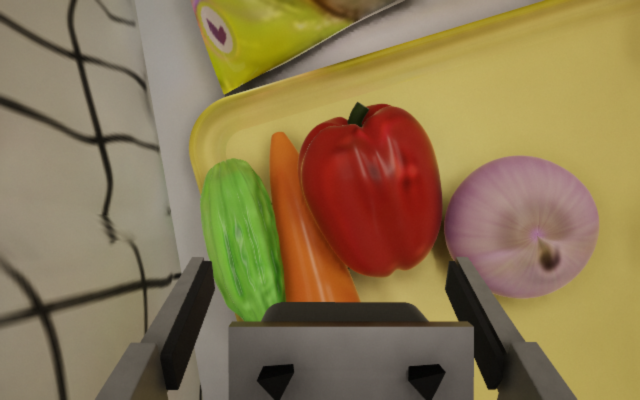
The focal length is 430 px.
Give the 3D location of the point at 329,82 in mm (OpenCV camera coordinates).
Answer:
(7, -82, 304)

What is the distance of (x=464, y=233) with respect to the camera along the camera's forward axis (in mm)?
237

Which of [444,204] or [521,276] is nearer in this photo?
[521,276]

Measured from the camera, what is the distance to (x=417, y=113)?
0.988 feet

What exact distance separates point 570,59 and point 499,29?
0.052 m

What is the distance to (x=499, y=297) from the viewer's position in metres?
0.283

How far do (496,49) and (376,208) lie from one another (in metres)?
0.160

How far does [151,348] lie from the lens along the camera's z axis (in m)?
0.106

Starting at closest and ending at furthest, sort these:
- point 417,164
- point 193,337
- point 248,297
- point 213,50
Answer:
point 193,337
point 417,164
point 248,297
point 213,50

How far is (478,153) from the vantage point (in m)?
0.293

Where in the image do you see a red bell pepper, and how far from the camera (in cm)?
(364, 191), 22.0 cm

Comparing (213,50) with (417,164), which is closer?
(417,164)

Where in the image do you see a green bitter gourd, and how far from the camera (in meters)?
(236,209), 0.262 meters

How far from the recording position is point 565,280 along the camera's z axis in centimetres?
23.4

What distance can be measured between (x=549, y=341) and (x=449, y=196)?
0.364 feet

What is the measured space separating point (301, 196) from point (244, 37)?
0.383 feet

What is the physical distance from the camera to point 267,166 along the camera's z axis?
0.313m

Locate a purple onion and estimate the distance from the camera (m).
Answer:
(538, 245), 0.222 m

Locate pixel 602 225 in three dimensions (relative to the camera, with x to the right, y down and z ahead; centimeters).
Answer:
(18.1, 1.6, 27.8)

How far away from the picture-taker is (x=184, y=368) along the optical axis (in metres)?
0.120
